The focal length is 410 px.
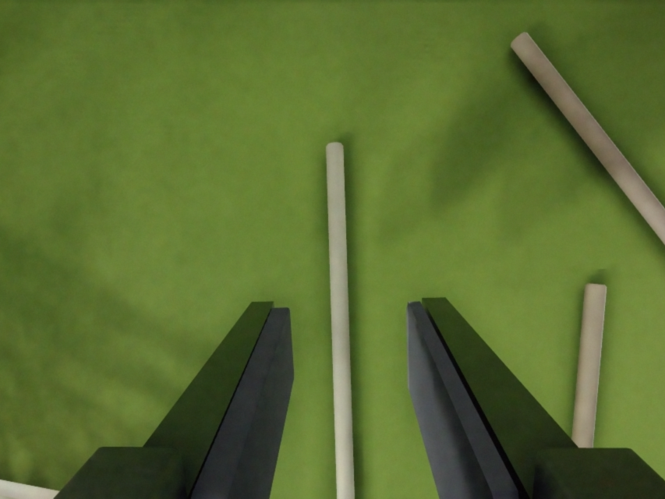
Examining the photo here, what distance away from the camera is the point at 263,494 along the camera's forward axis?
0.05 meters

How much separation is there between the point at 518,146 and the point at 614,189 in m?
0.03

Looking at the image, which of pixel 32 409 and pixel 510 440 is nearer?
pixel 510 440

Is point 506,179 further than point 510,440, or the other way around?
point 506,179

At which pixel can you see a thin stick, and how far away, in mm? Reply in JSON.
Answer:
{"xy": [338, 330], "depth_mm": 99}

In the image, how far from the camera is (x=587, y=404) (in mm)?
97

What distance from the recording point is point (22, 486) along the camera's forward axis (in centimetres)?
9.7

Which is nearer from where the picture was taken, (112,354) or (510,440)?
(510,440)

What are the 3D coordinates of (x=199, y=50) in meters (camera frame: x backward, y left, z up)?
(-0.106, 0.034, 0.052)

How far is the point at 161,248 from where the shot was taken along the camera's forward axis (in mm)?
105

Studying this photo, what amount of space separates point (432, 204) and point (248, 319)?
5.7cm

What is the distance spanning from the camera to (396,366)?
10.2 centimetres

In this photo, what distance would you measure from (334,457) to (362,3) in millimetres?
114

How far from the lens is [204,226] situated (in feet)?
0.34

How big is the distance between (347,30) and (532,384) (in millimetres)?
98

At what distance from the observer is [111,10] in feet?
0.35

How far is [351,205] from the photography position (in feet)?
0.34

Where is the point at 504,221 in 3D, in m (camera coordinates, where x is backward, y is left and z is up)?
(-0.102, -0.042, 0.007)
